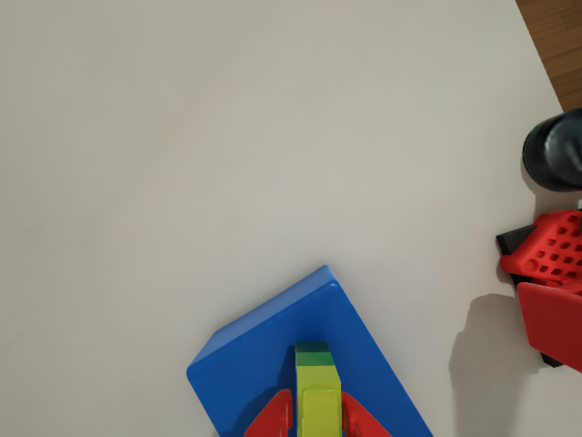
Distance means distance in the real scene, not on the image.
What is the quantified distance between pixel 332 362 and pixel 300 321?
3.6cm

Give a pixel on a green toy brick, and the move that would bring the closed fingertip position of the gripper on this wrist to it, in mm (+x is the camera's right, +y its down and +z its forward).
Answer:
[311,401], offset (5, -13, -17)

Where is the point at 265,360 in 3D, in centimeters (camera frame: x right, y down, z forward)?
(-1.4, 8.2, 12.2)

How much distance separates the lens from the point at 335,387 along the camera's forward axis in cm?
7.7

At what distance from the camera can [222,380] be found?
0.404 feet

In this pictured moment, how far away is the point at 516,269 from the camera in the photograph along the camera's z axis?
0.489 ft

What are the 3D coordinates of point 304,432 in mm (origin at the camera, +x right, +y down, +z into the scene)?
(5, 75, 74)

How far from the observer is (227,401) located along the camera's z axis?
4.82 inches

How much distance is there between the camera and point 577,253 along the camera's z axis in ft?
0.476

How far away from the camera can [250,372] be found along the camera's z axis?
0.402 ft

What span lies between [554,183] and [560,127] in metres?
0.038

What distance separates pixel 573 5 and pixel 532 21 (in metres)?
0.193

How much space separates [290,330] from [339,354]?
3.1cm

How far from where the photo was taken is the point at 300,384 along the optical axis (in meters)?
0.077

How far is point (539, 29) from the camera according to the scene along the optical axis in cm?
97.6

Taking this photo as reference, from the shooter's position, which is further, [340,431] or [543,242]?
[543,242]

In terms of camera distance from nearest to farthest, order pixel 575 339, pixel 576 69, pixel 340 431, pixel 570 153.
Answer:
1. pixel 340 431
2. pixel 575 339
3. pixel 570 153
4. pixel 576 69
